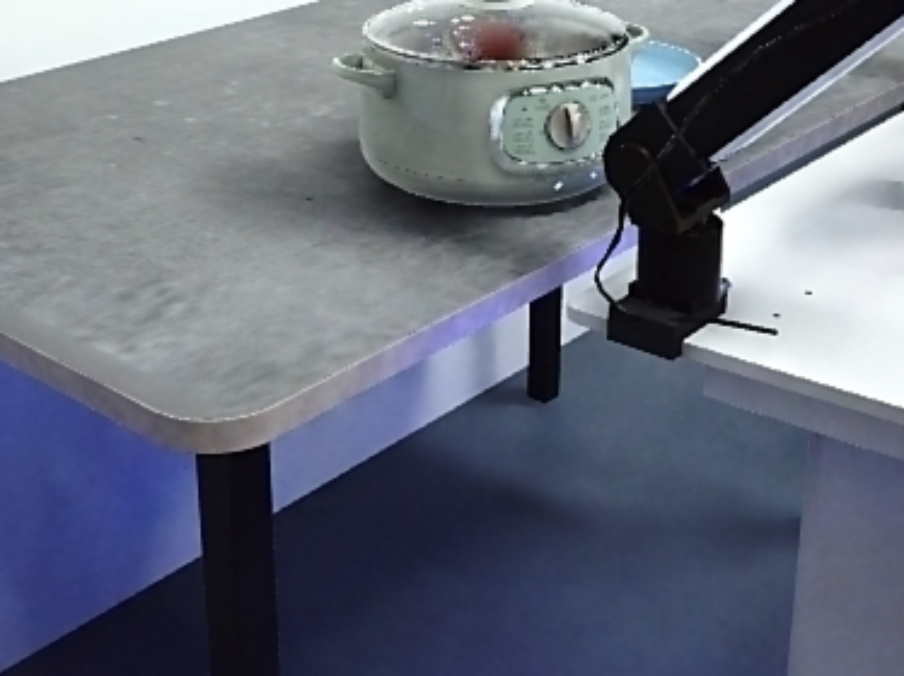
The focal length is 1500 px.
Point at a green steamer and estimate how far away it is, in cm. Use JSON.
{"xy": [511, 117], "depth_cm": 123.9}
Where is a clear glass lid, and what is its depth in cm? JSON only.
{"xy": [559, 32], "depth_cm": 127.7}
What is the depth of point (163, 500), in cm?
203.5
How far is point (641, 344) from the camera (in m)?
1.06
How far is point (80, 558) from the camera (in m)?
1.95
